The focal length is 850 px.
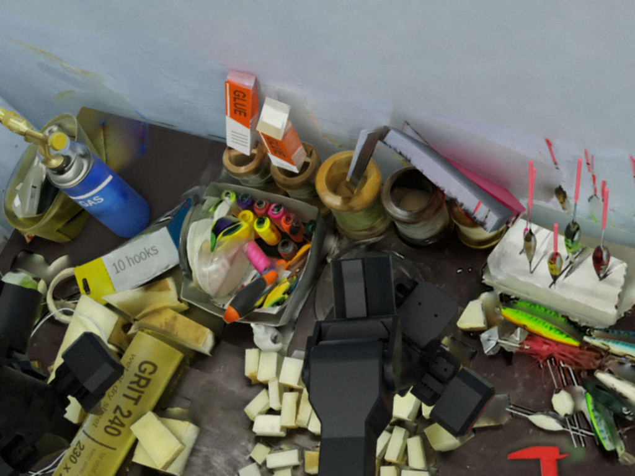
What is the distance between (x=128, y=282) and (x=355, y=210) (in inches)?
13.75

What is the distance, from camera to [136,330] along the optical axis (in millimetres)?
1146

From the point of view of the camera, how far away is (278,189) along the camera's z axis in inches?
45.95

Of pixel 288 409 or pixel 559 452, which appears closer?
pixel 559 452

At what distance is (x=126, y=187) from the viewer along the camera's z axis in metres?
1.178

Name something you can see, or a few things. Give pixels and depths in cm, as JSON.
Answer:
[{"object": "gas torch", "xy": [73, 175], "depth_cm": 107.8}, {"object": "small foam block", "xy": [271, 421], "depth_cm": 103.9}, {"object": "glue carton", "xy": [273, 112], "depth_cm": 100.2}, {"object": "white lure", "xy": [615, 385], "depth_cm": 94.3}, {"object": "float", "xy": [599, 255], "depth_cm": 89.2}]

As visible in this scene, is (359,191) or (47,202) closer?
(359,191)

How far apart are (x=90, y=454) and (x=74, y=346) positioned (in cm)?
21.5

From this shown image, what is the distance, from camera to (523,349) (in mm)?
1001

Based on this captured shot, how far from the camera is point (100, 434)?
3.448ft

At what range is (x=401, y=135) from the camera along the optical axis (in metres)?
0.915

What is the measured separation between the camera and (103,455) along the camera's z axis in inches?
41.20

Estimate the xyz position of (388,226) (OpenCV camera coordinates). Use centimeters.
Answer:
(9.3, -1.5, 111.3)

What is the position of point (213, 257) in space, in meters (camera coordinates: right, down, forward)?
(-0.130, 0.024, 1.064)

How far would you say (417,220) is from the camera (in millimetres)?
1007

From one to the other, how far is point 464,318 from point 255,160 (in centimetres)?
33.1

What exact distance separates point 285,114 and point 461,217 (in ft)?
0.792
